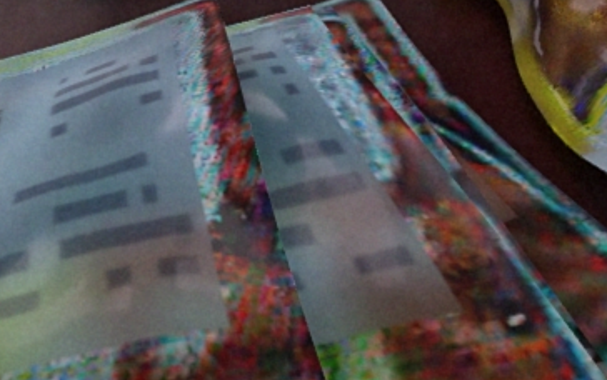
(1) How far does the spot at pixel (589, 94) lie from the point of view of this shot (mm)?
Solution: 118
(2) How far off is the spot at pixel (94, 155) from the spot at pixel (205, 337) (mm)?
Solution: 49
(3) From this vantage point, how far off is the spot at pixel (304, 230) (mm)?
Solution: 96
(4) Estimate how far the spot at pixel (589, 94) lies from the spot at pixel (304, 230) in the physical scene. Give it in mm.
Solution: 83
(5) In this picture, how far from the camera is the spot at pixel (549, 87) (mm)?
Solution: 129
(6) Straight-line distance, the spot at pixel (285, 179) to the spot at pixel (592, 182) (mm)?
Solution: 75
